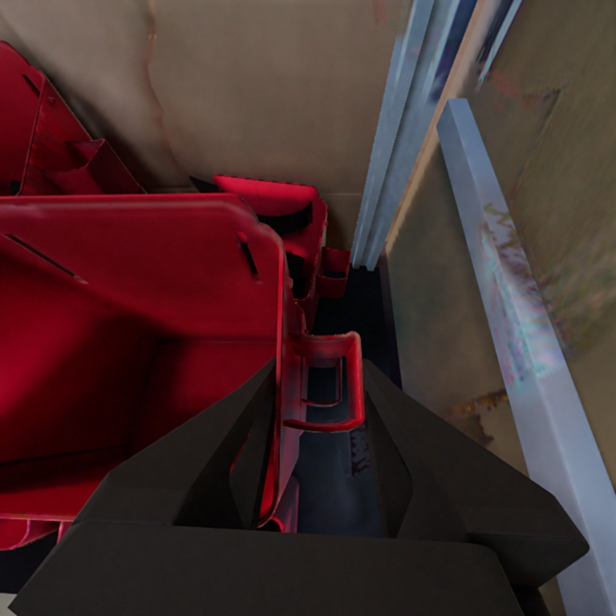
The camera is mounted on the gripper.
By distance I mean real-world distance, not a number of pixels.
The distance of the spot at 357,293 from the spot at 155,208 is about 33 cm.
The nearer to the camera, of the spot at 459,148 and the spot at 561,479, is the spot at 561,479.
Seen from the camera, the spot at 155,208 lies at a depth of 9 cm.
